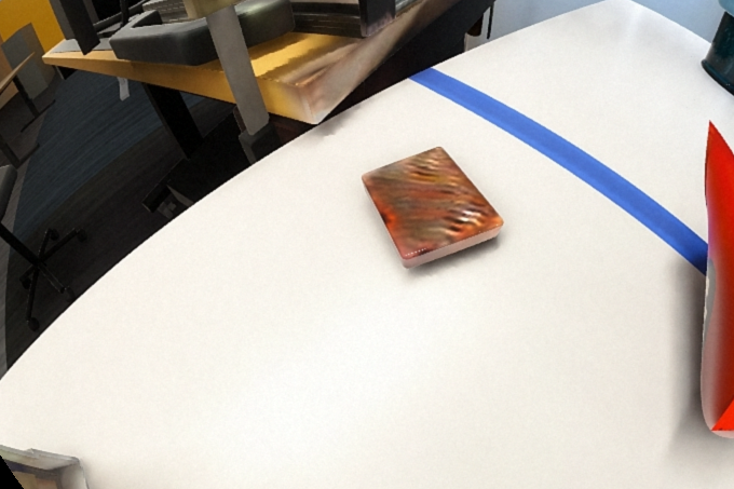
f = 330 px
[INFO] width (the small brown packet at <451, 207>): 4.2 centimeters
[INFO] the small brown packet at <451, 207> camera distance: 12.6 centimeters
